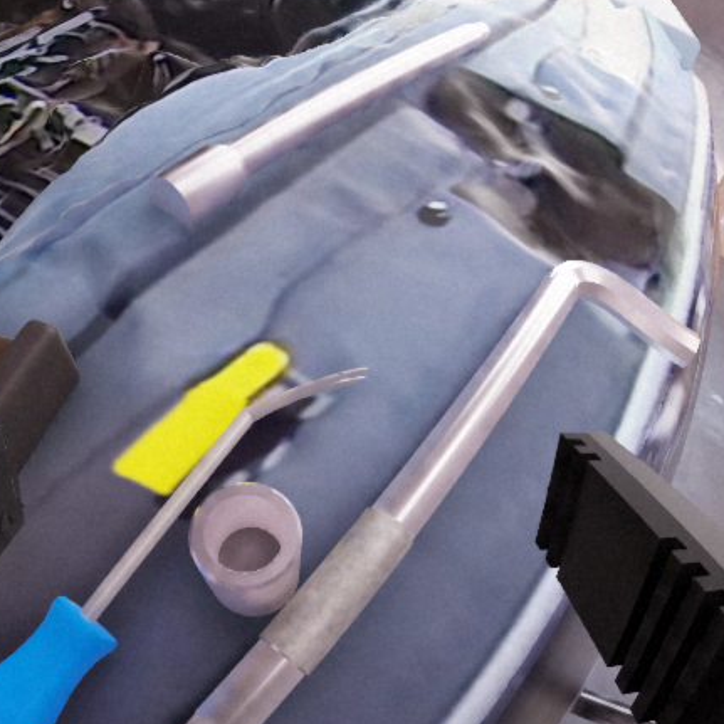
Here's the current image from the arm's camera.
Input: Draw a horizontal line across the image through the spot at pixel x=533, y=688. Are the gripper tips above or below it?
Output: above
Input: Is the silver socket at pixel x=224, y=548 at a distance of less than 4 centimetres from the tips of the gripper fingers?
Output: no
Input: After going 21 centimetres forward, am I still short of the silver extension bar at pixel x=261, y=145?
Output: no
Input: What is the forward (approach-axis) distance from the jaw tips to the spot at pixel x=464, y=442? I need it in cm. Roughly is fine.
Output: 9 centimetres
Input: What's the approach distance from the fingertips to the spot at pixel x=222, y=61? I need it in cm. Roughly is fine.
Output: 30 centimetres
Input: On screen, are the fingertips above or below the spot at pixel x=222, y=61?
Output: below
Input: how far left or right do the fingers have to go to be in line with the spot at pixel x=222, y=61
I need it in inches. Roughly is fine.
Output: left: 2 inches
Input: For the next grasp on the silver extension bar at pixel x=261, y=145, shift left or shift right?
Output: left
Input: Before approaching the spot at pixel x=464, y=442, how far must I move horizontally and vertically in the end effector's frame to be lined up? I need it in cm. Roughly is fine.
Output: right: 5 centimetres and down: 3 centimetres
